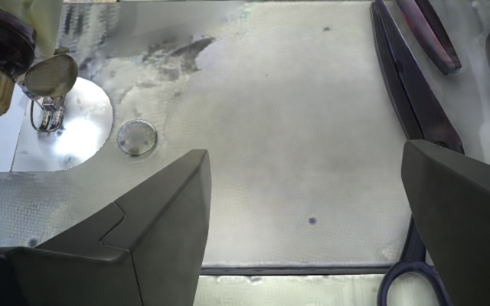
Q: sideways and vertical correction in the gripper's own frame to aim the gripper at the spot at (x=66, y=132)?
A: Left 12.6 cm, down 5.7 cm.
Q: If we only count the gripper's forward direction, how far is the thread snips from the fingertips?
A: About 18.6 cm.
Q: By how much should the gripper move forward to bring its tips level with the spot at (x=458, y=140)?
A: About 13.0 cm.
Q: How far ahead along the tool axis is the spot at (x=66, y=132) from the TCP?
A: About 14.2 cm.
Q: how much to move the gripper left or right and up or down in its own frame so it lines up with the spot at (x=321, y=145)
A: Right 2.7 cm, down 6.1 cm.
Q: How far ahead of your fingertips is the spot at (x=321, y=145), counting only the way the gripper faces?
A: About 13.6 cm.
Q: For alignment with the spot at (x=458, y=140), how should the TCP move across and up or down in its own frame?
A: Right 10.2 cm, down 5.4 cm.
